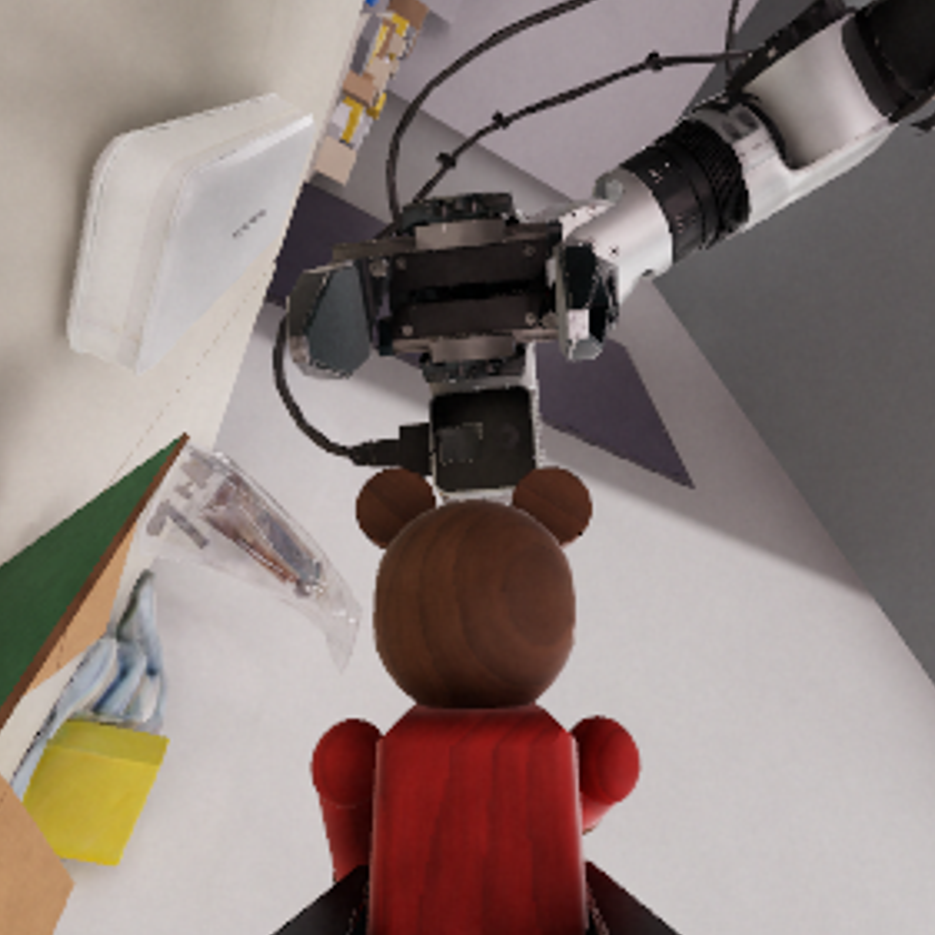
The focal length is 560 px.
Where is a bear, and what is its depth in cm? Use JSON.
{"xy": [480, 876], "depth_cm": 5.7}
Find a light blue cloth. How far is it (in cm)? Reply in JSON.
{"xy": [118, 697], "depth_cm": 58.0}
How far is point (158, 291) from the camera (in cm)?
20.0
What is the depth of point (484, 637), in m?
0.066
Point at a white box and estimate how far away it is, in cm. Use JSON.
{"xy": [174, 251], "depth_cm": 19.4}
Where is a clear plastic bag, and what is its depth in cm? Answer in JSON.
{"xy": [204, 487], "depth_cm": 59.3}
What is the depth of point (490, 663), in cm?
6.7
